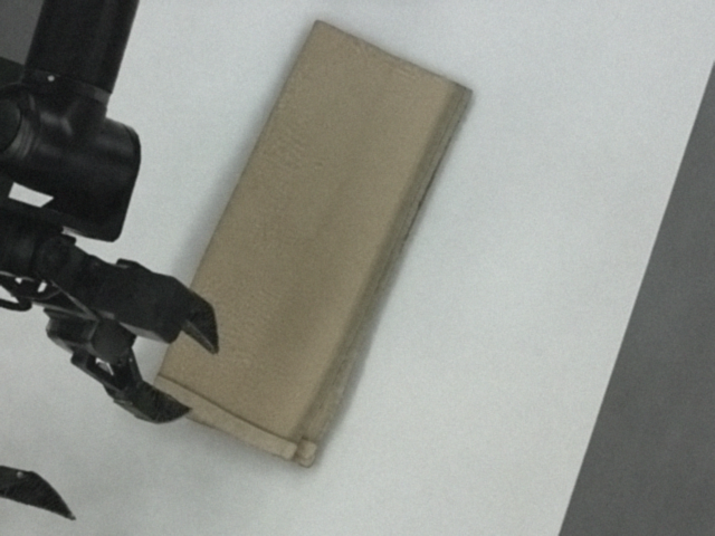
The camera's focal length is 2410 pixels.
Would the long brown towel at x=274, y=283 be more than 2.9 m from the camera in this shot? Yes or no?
No

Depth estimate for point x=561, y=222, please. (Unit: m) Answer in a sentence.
Relative to the camera, point x=561, y=222 sits at a depth of 2.29 m.

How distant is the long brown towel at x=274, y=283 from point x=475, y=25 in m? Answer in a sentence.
The real-world distance between point x=475, y=25 and the long brown towel at x=274, y=283 is approximately 0.33 m.

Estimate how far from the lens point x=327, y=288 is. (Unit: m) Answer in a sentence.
In this image, the depth of point x=327, y=288 is roughly 2.26 m.

